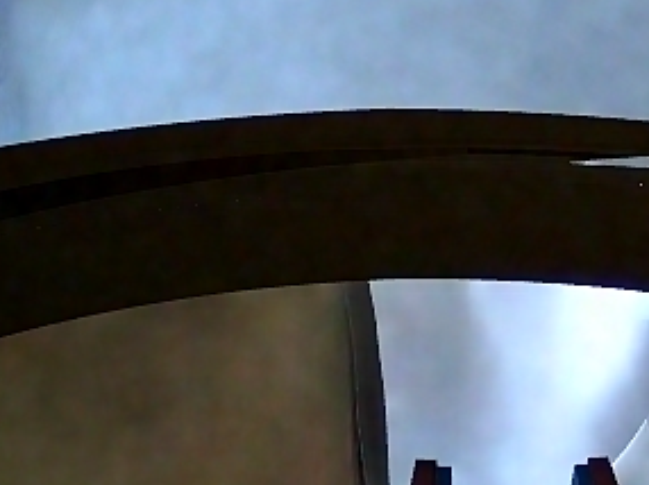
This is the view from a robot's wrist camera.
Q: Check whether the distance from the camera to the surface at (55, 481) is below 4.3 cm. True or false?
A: False
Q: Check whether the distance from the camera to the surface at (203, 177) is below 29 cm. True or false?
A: True
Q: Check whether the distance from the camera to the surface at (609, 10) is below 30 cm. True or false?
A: False
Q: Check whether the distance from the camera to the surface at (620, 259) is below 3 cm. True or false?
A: True
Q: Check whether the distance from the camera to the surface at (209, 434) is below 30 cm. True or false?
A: True
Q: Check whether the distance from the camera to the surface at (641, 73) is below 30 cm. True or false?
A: False
